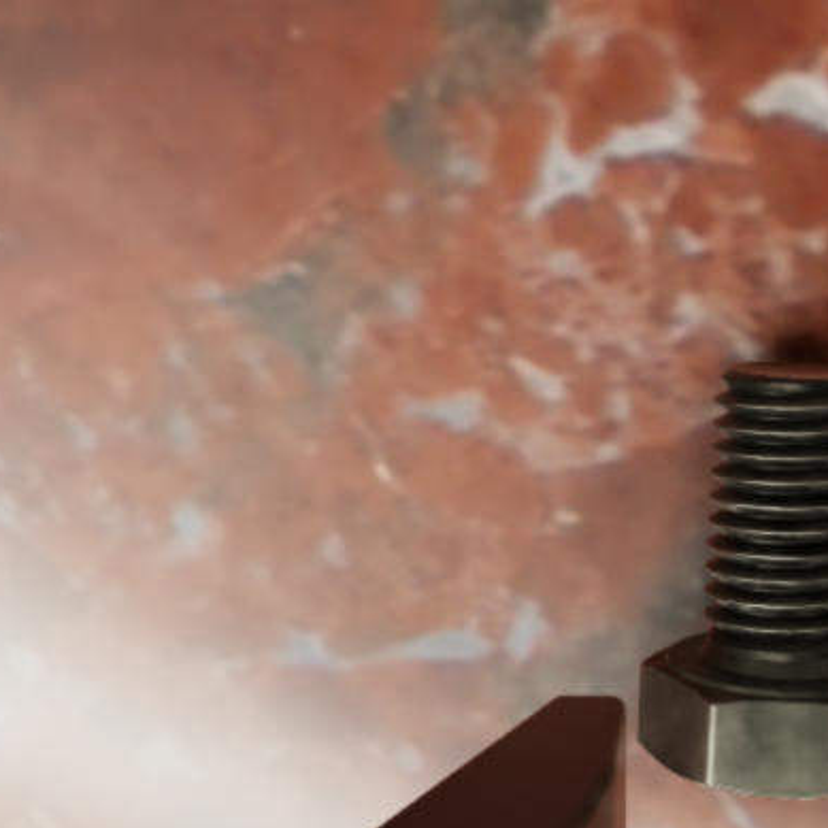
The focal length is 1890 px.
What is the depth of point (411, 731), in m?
0.174
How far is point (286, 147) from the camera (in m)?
0.156
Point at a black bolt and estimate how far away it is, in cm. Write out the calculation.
Position in the image: (733, 718)
Edge pixels: (777, 797), (794, 362)
Span in pixels = √((794 − 777)² + (797 − 362)²) = 435 px
Real span ≈ 3.5 cm
Distance = focal length × real span / span in pixels = 1890 × 3.5 / 435 = 15.2 cm
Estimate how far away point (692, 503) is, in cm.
16.6
